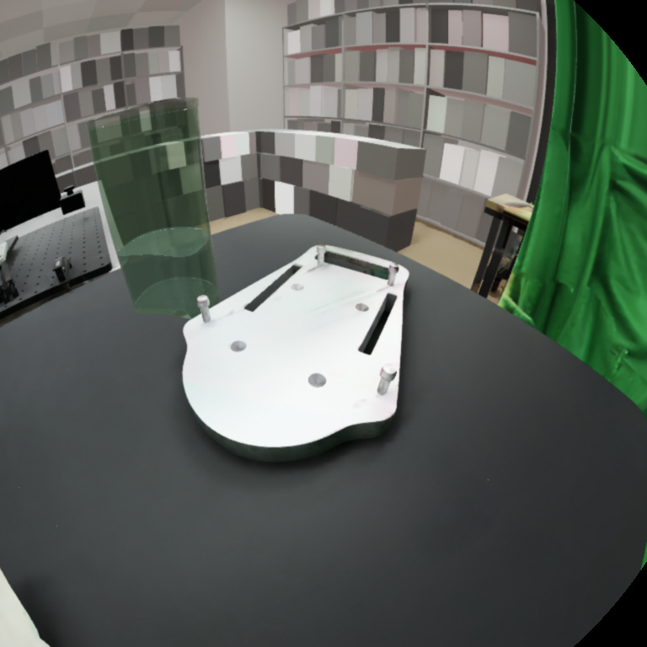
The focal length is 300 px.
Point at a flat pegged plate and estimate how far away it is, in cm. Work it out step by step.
Pixel: (268, 364)
Edge pixels: (186, 343), (399, 362)
Size in the image = √((399 − 186)² + (362 − 343)²) = 214 px
True size ≈ 17.4 cm
Depth = focal length × true size / size in the image = 300 × 17.4 / 214 = 24.4 cm
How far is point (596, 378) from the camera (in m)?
0.209
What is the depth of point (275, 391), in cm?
20.4
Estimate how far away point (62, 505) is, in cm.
14.5
